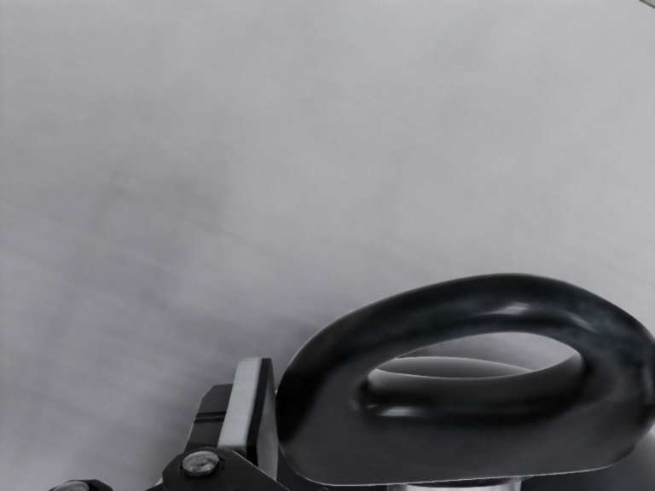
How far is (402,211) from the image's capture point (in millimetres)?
240

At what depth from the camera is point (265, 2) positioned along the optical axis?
0.21 m

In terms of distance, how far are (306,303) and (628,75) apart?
128mm

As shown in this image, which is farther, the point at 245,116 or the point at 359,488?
the point at 245,116

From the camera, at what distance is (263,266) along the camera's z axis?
24.8 cm

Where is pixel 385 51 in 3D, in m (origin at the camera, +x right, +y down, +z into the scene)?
(0.018, -0.059, 0.218)

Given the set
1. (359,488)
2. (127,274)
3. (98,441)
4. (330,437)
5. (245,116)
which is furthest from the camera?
(98,441)

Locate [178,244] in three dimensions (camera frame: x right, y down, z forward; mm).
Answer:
(-50, 0, 244)

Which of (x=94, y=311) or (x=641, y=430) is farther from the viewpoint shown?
(x=94, y=311)

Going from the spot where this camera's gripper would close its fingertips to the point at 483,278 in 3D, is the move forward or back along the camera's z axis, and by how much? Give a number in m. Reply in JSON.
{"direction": "back", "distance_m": 0.038}

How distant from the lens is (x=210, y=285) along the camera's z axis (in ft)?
0.82

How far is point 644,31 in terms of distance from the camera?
217 mm

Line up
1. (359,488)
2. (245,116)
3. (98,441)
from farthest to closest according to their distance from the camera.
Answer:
(98,441), (245,116), (359,488)

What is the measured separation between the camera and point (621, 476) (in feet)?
0.64

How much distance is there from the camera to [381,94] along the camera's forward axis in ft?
0.73

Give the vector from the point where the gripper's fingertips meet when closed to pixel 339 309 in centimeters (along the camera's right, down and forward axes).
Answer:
(-2.7, -0.3, 8.9)

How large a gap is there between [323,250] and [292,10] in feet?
0.26

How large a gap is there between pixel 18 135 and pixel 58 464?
0.439ft

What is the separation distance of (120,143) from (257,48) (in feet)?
0.18

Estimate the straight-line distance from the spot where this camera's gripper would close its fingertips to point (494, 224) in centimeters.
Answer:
8.6

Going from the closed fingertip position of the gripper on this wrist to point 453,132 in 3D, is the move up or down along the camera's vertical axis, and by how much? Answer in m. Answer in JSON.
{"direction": "up", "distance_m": 0.062}

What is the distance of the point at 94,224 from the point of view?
0.788 feet

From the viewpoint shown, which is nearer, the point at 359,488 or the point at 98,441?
the point at 359,488

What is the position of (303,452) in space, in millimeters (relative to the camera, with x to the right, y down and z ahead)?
(-5, 43, 150)

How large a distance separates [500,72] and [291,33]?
0.213 feet

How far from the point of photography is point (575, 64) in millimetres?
220

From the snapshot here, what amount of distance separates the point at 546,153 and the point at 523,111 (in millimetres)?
17
